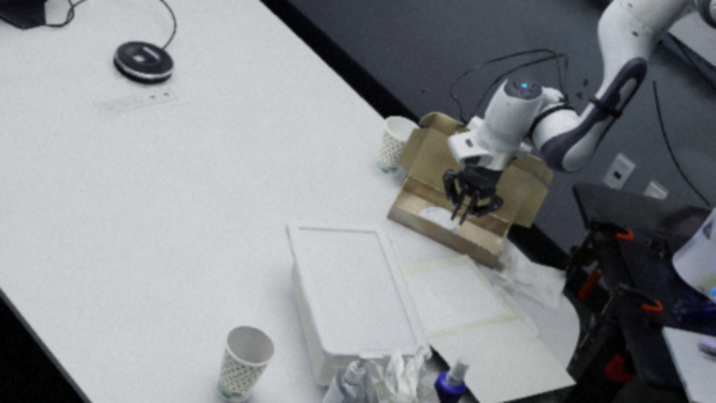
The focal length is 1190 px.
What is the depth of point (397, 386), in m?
1.96
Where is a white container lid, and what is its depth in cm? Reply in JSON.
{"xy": [372, 284], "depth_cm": 216.6}
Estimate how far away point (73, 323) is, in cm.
204.7
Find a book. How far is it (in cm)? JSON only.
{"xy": [503, 360], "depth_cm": 222.3}
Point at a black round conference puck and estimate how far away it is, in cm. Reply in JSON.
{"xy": [138, 54], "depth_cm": 267.1}
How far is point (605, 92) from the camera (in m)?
2.15
